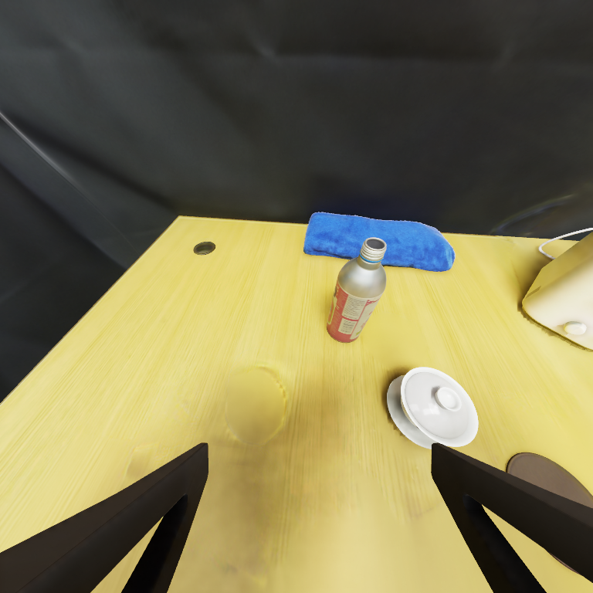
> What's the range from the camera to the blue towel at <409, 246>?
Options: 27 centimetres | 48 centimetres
48 centimetres
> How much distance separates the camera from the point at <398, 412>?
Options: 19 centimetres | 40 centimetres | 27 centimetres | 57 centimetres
27 centimetres
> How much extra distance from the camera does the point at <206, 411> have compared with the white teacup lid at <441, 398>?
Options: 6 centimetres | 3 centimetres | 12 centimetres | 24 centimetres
6 centimetres
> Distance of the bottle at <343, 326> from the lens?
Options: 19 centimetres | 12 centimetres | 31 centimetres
31 centimetres
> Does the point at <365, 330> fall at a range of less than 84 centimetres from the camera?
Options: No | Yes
Yes
